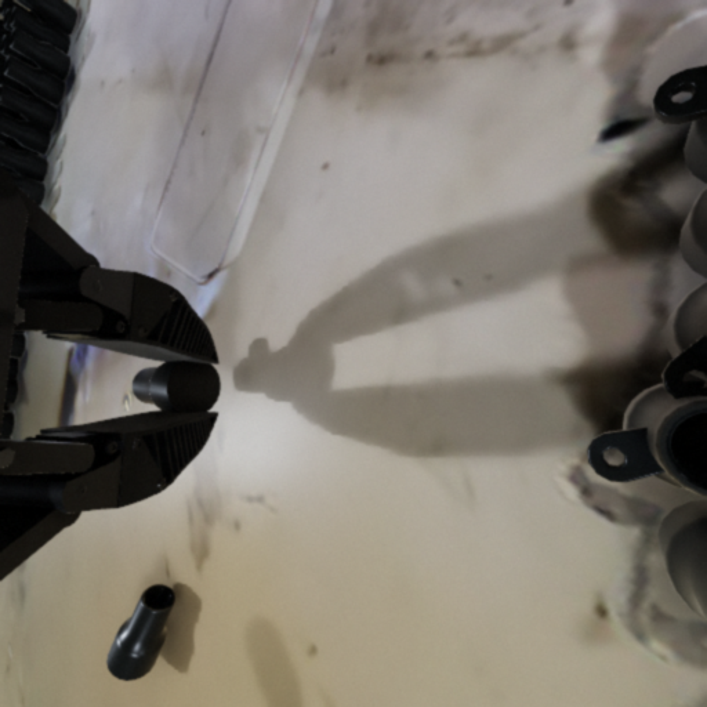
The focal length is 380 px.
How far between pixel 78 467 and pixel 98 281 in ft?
0.164

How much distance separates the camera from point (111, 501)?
0.363 feet

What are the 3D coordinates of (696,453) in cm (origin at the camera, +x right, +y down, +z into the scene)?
(7.9, 2.3, 8.8)

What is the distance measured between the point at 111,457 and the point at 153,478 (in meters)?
0.021

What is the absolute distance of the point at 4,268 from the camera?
0.221 ft

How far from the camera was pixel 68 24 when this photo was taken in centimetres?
37.4

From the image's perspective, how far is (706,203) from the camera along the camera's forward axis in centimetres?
9.0

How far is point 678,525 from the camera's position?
9.3cm

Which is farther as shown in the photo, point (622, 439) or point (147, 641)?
point (147, 641)

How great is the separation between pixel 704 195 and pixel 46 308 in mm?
159

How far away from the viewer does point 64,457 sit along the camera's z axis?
0.094 meters

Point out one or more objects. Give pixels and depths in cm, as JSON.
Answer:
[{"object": "black stepped cylinder", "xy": [202, 394], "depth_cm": 17.5}]

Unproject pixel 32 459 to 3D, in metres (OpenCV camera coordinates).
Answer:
(-0.072, 0.024, 0.086)

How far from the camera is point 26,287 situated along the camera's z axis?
10.2 cm

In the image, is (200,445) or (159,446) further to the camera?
(200,445)

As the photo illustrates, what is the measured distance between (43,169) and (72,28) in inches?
5.53

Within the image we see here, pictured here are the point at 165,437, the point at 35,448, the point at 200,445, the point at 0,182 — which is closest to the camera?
the point at 0,182

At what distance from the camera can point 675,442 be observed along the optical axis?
0.297 ft
